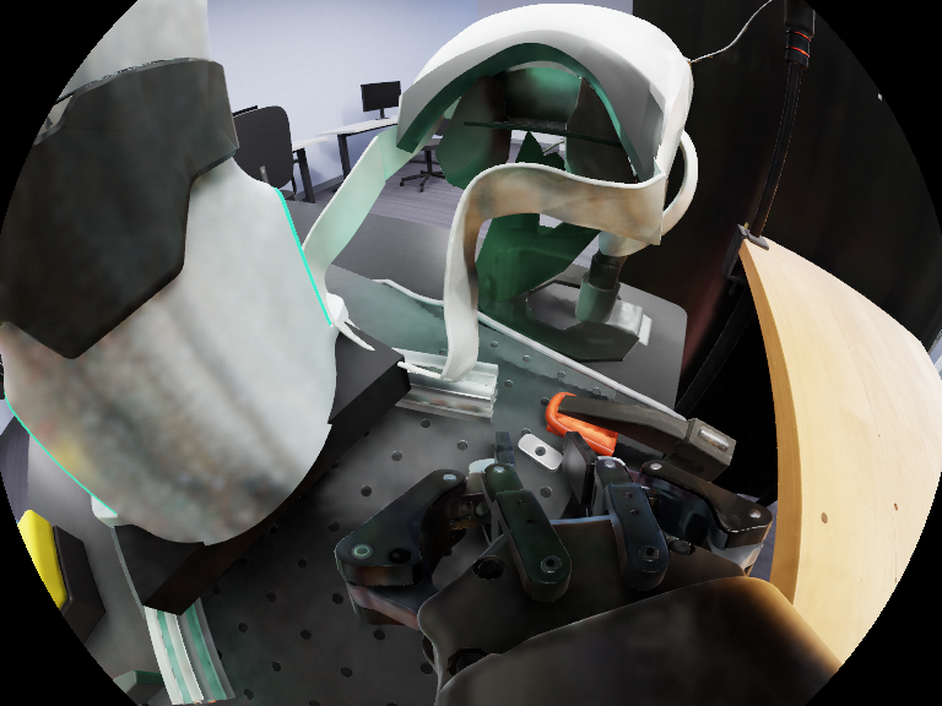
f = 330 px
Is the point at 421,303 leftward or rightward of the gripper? left
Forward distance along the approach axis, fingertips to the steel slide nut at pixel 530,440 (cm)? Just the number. 0.6
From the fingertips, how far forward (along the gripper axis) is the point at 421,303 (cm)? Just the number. 11.3
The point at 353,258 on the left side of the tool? yes
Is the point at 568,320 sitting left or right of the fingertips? right
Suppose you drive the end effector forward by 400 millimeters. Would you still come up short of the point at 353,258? no
